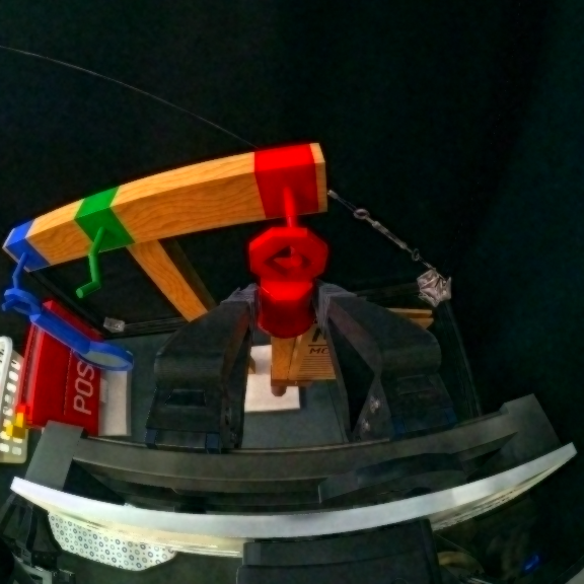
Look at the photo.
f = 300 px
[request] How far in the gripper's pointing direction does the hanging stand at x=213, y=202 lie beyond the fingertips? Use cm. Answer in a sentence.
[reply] The remaining forward travel before the fingers are even with the hanging stand at x=213, y=202 is 2.8 cm.
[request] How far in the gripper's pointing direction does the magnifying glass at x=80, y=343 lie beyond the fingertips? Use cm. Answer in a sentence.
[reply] The remaining forward travel before the fingers are even with the magnifying glass at x=80, y=343 is 2.8 cm.
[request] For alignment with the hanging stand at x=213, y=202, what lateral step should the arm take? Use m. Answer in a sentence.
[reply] In the left-right direction, the hanging stand at x=213, y=202 is displaced from the claw by 0.038 m left.
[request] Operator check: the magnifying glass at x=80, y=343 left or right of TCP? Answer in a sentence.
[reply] In this image, the magnifying glass at x=80, y=343 sits on the gripper's left.
